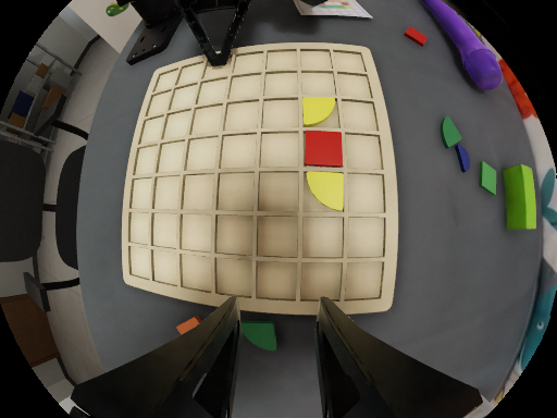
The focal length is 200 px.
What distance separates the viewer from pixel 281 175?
0.136m

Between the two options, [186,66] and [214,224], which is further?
[186,66]

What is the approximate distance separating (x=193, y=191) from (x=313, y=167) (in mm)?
89

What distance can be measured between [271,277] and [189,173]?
9.5 centimetres

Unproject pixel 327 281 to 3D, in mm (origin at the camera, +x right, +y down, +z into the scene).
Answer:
(33, 48, 126)

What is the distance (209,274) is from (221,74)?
6.67 inches

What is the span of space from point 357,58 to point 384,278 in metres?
0.184

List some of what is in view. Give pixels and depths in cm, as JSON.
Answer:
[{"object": "green quarter round tile", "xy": [265, 332], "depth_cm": 12.5}, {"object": "green square tile", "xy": [490, 174], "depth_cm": 11.3}, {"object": "red square tile", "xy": [326, 148], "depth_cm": 12.9}, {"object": "yellow quarter round tile", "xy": [324, 187], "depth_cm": 12.7}, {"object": "green block", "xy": [506, 180], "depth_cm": 10.9}, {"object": "wooden grid board", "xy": [186, 205], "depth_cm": 14.2}]

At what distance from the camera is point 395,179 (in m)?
0.123

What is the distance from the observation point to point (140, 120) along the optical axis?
15.2 cm

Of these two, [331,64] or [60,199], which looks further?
[60,199]

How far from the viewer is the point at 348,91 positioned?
0.136 meters

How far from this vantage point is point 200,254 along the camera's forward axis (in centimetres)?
13.4

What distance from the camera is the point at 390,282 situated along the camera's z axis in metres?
0.118

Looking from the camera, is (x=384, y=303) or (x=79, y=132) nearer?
(x=384, y=303)

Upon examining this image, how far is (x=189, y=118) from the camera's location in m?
0.145

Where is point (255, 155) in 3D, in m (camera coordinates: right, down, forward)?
(-0.017, -0.038, 0.139)

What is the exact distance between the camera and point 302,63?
142 millimetres
